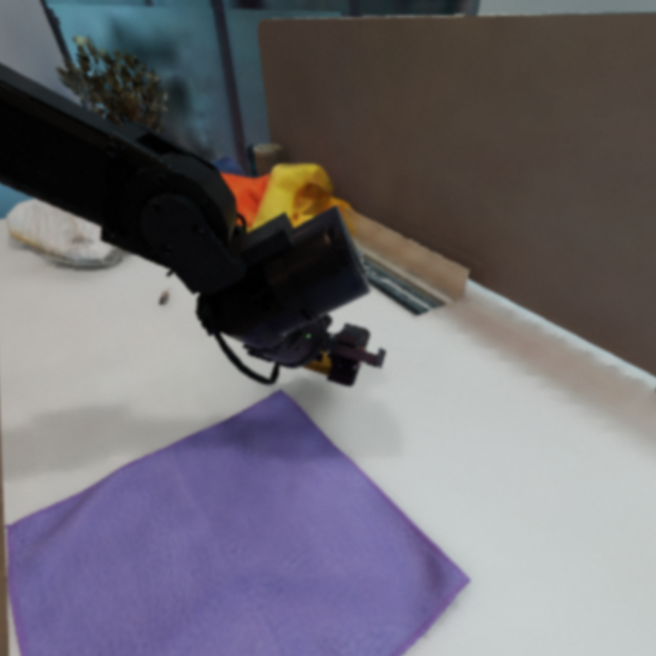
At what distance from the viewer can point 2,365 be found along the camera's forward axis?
1.789ft

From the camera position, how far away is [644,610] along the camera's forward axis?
9.51 inches

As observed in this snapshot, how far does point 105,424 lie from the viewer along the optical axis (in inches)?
17.44

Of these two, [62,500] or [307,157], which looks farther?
[307,157]

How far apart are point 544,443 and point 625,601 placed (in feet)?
0.55

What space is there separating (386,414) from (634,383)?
338mm

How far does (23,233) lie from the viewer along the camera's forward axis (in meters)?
0.88

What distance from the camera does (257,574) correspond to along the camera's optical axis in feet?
0.93

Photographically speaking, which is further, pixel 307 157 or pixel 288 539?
pixel 307 157

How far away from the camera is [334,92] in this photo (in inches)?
34.46

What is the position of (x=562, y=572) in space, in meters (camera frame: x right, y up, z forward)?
(0.202, -0.209, 0.270)

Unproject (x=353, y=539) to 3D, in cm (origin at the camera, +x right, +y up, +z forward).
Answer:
(2.4, -19.2, 30.2)

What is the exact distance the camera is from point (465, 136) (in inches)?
24.58

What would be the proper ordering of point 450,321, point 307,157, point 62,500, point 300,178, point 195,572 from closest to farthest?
point 195,572 → point 62,500 → point 450,321 → point 300,178 → point 307,157

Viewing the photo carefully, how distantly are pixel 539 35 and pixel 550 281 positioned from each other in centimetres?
27.8

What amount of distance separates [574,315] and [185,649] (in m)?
0.59

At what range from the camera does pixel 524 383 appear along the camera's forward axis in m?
0.48
